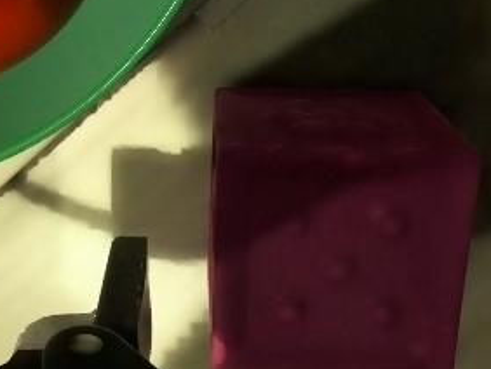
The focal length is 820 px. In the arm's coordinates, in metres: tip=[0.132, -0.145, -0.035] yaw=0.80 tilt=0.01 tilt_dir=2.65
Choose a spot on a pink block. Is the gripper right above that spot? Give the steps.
Pink block: pixel (378, 183)
Spot straight below the gripper: (333, 248)
Error right in the picture ≈ 0.008 m
Error up in the picture ≈ 0.015 m
Picture right, in the arm's axes = (cos(yaw), sin(yaw)) = (cos(0.80), sin(0.80)) = (0.697, 0.717)
Picture up, in the arm's axes = (-sin(yaw), cos(yaw)) = (-0.717, 0.697)
Move = error right × picture right + error up × picture up = 0.008 × (0.697, 0.717) + 0.015 × (-0.717, 0.697) = (-0.005, 0.016) m
Goal = tip + move = (0.132, -0.145) + (-0.005, 0.016) = (0.127, -0.129) m
Distance to move = √((-0.005)² + 0.016²) = 0.017 m
Lined up (within 0.02 m)? 0.017 < 0.02, so yes
